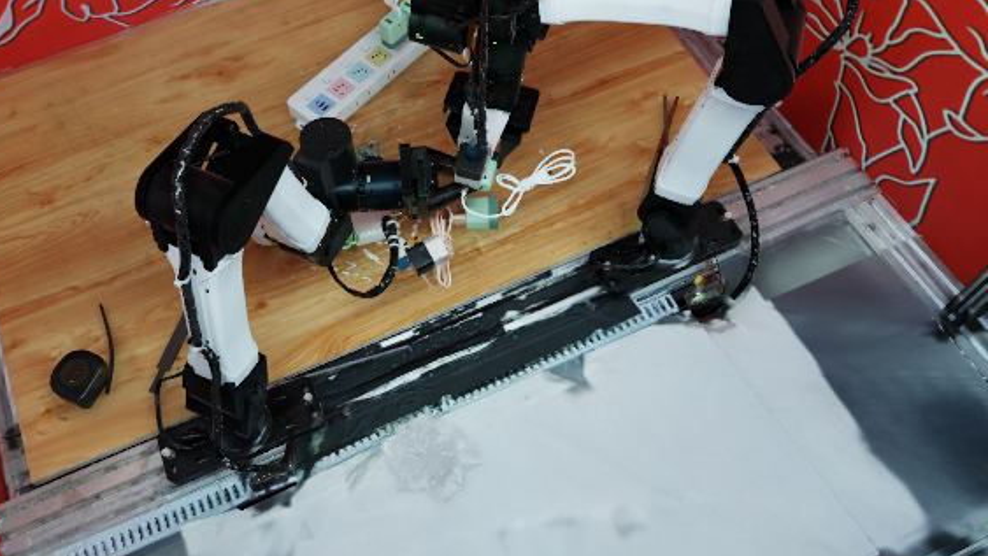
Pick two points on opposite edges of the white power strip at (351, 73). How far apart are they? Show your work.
True size ≈ 8.3 cm
Endpoints: (338, 57), (371, 97)
Apparent size = √((371 − 338)² + (97 − 57)²) = 52 px
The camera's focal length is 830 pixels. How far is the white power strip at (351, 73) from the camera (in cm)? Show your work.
Distance = focal length × true size ÷ apparent size = 830 × 8.3 ÷ 52 = 132.5 cm
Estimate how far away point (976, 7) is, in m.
0.906
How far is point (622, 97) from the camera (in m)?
1.261
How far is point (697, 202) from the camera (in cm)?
97.4
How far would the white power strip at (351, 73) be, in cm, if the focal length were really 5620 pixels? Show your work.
Distance = focal length × true size ÷ apparent size = 5620 × 8.3 ÷ 52 = 897.0 cm
